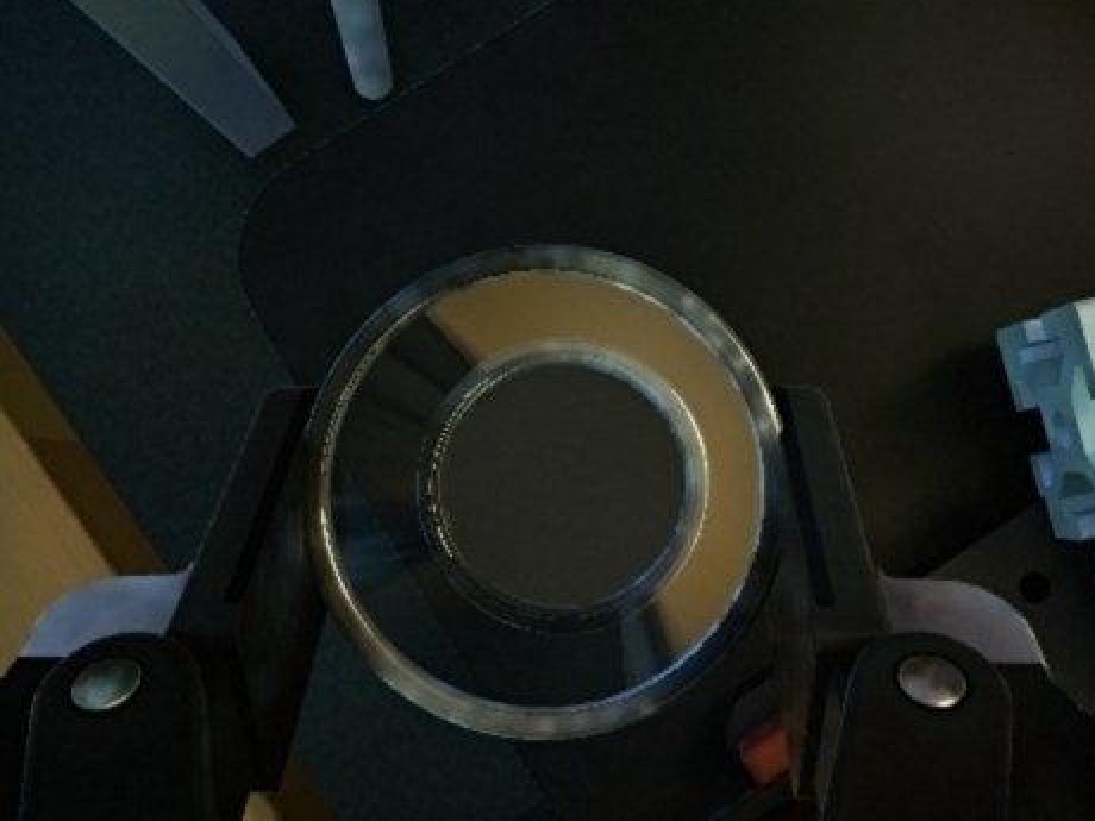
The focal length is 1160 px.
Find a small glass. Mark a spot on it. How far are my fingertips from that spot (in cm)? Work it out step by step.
Where the fingertips would meet: at (552, 438), depth ≈ 13.3 cm
Small glass: at (562, 531), depth ≈ 14.7 cm
Forward = object depth - fingertip depth = 14.7 - 13.3 = 1.4 cm
Right of the fingertips ≈ 0.1 cm
Down from the fingertips ≈ 1.3 cm
Distance = √(forward² + right² + down²) = √(1.4² + 0.1² + 1.3²) = 1.9 cm
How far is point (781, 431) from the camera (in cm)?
11.6
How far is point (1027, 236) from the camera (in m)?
0.232
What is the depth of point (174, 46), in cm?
80.1
